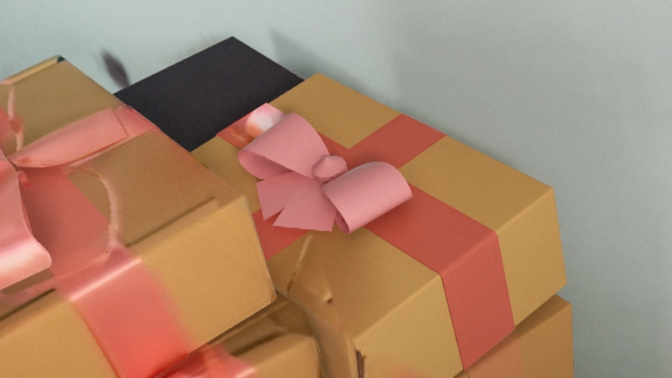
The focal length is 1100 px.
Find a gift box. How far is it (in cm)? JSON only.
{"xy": [373, 181], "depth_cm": 35.4}
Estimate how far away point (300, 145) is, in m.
0.383
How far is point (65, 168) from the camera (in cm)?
33.5
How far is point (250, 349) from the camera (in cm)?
33.6
